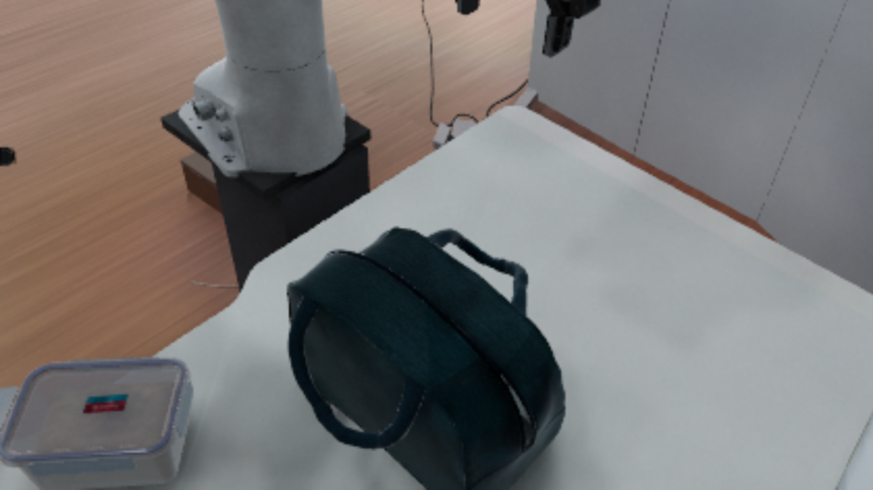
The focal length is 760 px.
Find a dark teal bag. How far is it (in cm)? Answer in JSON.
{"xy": [373, 318], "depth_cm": 54.9}
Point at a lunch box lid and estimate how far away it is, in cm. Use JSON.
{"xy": [144, 391], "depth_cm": 61.6}
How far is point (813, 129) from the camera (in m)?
1.770
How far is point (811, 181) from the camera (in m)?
1.818
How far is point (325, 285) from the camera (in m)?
0.573
